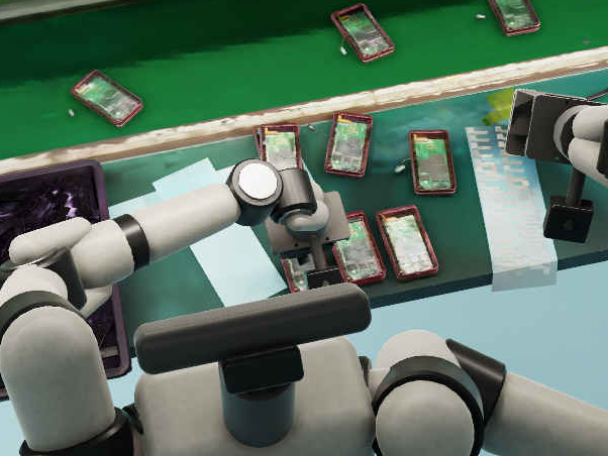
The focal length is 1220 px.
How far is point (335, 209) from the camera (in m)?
1.54
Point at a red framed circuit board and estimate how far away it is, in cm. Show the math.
Pixel: (349, 154)
Edge pixels: (329, 141), (368, 147)
Size in the image = √((368 − 329)² + (147 − 141)²) = 39 px
Real size ≈ 5.7 cm
Depth = focal length × real size / size in the image = 1220 × 5.7 / 39 = 178.3 cm
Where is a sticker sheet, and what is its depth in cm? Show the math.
Pixel: (525, 212)
Edge pixels: (481, 210), (543, 201)
Size in the image = √((543 − 481)² + (210 − 201)²) = 63 px
Real size ≈ 8.8 cm
Depth = focal length × real size / size in the image = 1220 × 8.8 / 63 = 170.4 cm
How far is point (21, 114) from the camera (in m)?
1.88
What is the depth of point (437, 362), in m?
1.04
